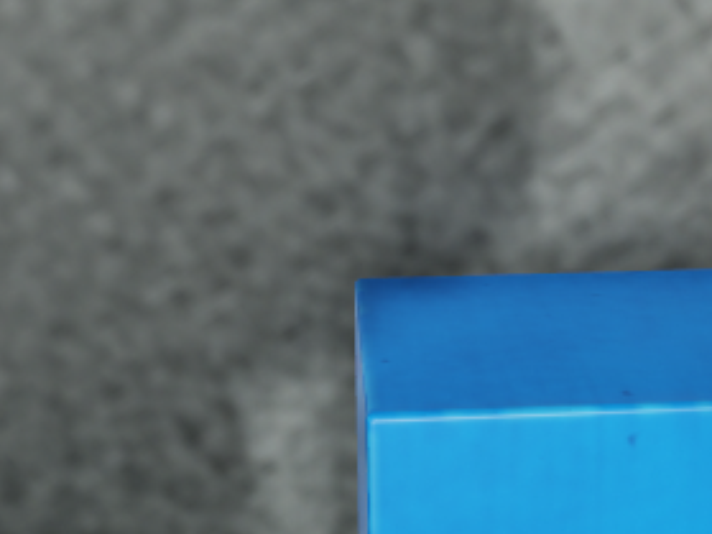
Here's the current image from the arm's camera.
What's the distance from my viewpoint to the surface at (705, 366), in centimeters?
The estimated depth of the surface at (705, 366) from the camera is 11.7cm.
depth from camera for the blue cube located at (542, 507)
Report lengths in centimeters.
From the viewpoint of this photo, the blue cube located at (542, 507) is 11.2cm away.
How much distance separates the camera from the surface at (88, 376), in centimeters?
Looking through the camera, the surface at (88, 376) is about 14.0cm away.
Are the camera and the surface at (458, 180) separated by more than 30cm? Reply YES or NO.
NO
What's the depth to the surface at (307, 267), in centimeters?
From the lens, the surface at (307, 267) is about 13.8cm away.
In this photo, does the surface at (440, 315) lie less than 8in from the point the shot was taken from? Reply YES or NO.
YES
